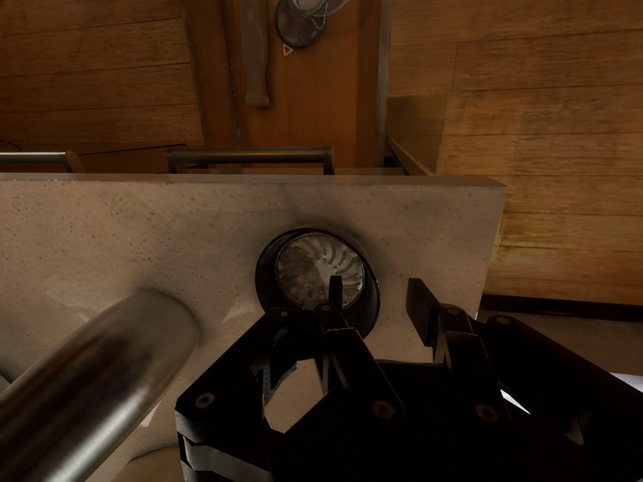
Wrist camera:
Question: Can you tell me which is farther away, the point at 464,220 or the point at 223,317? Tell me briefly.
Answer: The farther one is the point at 223,317.

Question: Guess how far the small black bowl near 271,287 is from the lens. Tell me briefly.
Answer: The small black bowl near 271,287 sits about 8.4 inches away.

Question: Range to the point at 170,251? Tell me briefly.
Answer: The camera is 9.1 inches from the point at 170,251.

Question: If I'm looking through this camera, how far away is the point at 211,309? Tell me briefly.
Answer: Looks like 9.8 inches.

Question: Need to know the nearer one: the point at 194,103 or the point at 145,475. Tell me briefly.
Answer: Going with the point at 145,475.

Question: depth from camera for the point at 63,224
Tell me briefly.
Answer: 9.5 inches or so.

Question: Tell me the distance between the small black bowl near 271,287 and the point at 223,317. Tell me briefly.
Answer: Just about 2.8 inches.

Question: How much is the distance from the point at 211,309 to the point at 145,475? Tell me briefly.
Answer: It comes to 9.3 inches.

